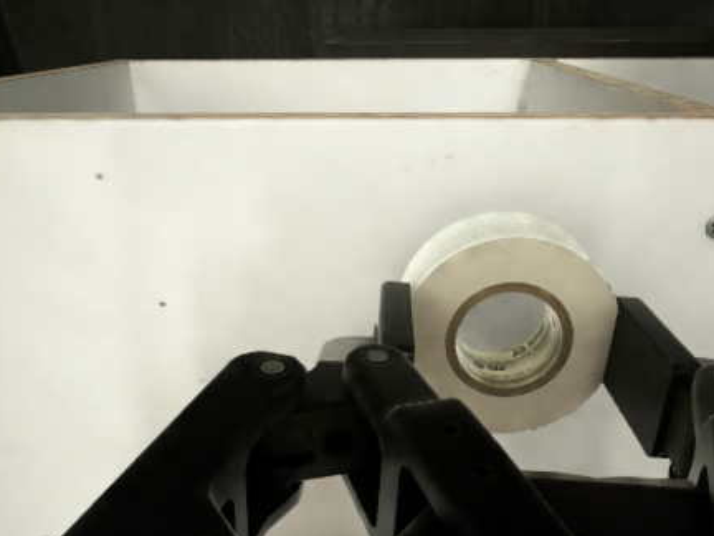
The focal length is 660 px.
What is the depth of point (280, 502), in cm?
11.6
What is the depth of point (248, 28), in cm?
97.5
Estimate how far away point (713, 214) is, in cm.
20.4
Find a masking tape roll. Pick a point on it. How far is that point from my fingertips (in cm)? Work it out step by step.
Where the fingertips would meet: at (503, 319), depth: about 16.9 cm
Masking tape roll: at (466, 373), depth: about 16.5 cm
Forward = object depth - fingertip depth = 16.5 - 16.9 = -0.4 cm
Right of the fingertips: about -1.0 cm
Down from the fingertips: about 1.3 cm
Straight-line distance = sqrt(forward^2 + right^2 + down^2) = sqrt((-0.4)^2 + (-1.0)^2 + 1.3^2) = 1.7 cm
